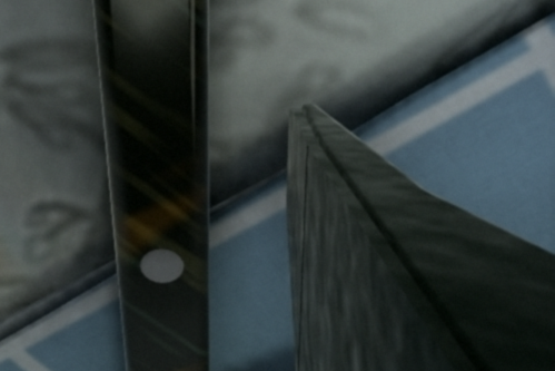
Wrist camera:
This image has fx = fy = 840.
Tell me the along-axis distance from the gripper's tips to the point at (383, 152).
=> About 14 mm
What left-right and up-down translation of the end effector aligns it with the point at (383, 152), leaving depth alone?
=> Right: 32 mm, then up: 6 mm
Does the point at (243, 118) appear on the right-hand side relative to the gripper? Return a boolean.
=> True
